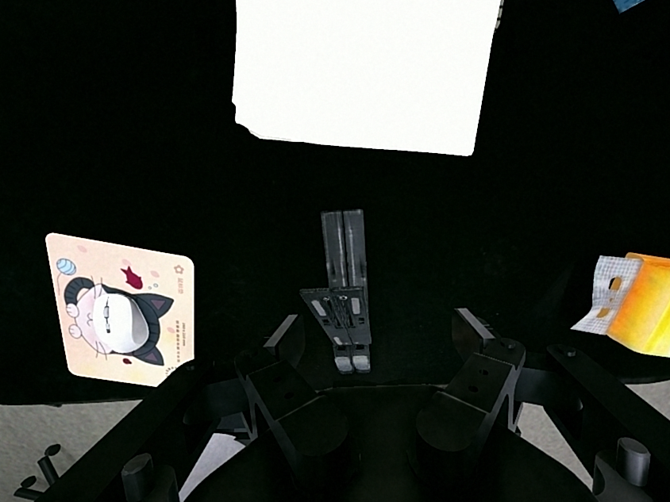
Up-down offset from the TCP line to the yellow tissue pack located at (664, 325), per the wrist camera? Tell me briefly. Just 8.4 cm down.
Is my end effector aligned on the folded laptop stand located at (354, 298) inside 1 cm? Yes or no? No.
How far must I push the gripper forward so the fingertips line up with the folded laptop stand? Tell me briefly. About 9.8 cm, forward only.
